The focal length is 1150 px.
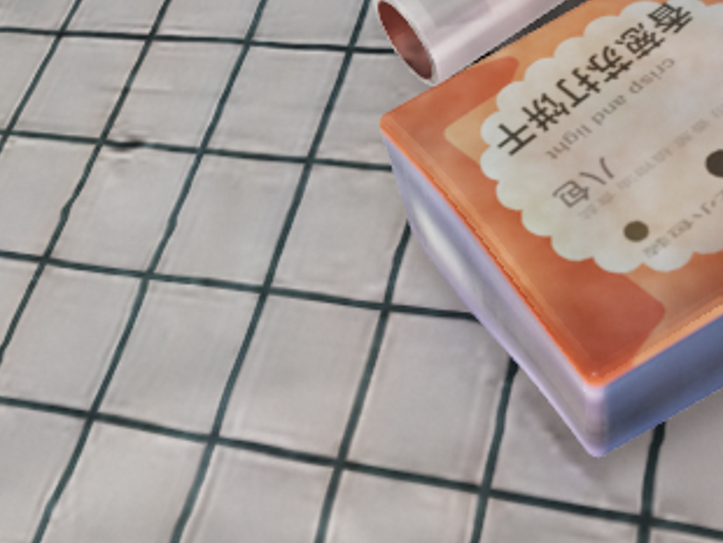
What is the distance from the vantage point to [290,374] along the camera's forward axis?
0.320 m

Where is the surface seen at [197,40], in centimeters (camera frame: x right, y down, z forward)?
(-5.8, -8.2, 40.1)

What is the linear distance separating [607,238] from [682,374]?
0.036 m

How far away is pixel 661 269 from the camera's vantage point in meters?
0.252

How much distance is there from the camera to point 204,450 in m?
0.314

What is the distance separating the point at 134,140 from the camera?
0.381 metres

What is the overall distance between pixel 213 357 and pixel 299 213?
0.052 meters

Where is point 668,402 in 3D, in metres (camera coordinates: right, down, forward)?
(0.073, 0.031, 0.276)

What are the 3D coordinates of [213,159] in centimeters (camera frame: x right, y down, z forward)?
(-4.8, -3.6, 36.9)

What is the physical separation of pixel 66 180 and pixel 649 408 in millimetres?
206

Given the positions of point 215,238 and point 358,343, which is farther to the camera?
point 215,238

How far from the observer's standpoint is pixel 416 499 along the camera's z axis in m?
0.293

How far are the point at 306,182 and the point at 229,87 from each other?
53 millimetres

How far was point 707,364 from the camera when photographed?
0.885 feet

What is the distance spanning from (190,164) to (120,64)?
60 millimetres

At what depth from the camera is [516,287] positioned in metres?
0.261

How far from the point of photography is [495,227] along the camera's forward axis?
268 mm

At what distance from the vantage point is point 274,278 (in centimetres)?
33.9

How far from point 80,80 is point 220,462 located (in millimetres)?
163
